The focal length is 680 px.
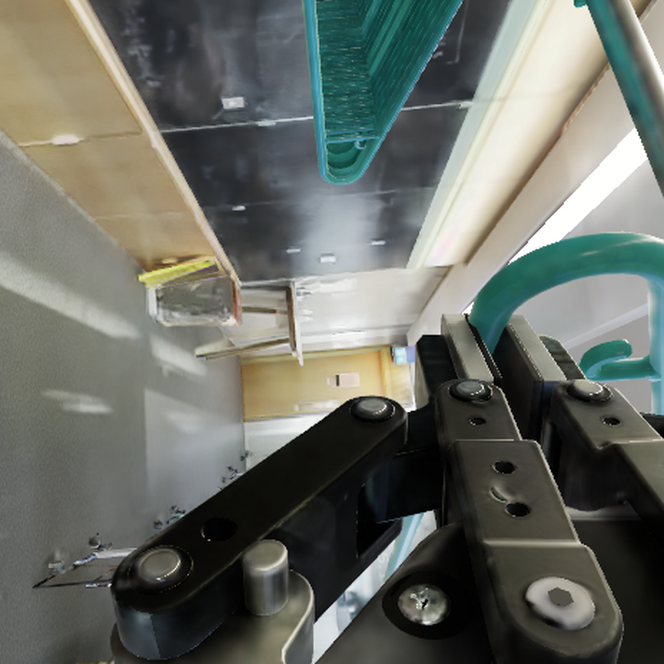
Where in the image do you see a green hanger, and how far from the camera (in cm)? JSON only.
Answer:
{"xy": [492, 319], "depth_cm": 14.8}

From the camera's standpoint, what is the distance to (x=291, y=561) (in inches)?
3.74

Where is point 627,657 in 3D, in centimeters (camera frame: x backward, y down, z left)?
(-7.2, 3.4, -3.1)

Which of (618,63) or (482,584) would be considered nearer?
(482,584)

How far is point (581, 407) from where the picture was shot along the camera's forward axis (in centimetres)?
11.8

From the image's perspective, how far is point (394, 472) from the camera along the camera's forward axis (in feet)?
0.379

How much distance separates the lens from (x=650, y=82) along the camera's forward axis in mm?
432

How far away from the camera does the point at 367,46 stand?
678 millimetres

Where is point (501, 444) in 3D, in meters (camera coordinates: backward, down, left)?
(-0.098, 0.016, -0.024)

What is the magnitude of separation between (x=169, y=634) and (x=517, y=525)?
42 mm

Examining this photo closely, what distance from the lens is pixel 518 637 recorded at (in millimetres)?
64

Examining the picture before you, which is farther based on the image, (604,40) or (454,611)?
(604,40)

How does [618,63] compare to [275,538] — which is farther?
[618,63]

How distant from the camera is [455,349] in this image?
145 millimetres

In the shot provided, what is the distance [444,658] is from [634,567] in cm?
2.8

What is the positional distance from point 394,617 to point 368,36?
0.683m

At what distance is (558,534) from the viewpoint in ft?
0.262

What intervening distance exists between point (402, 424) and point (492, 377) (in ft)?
0.089
